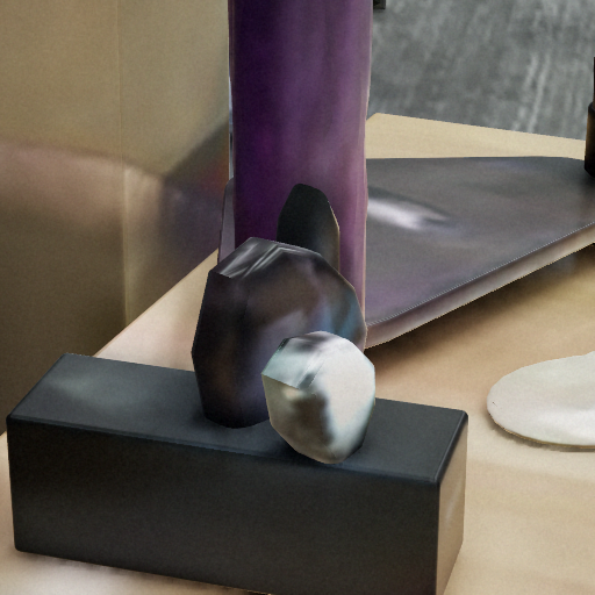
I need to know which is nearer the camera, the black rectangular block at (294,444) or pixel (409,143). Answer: The black rectangular block at (294,444).
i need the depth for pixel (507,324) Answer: ~643 mm.
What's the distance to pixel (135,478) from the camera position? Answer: ~484 mm.
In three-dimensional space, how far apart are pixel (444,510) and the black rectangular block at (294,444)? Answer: ~41 mm.
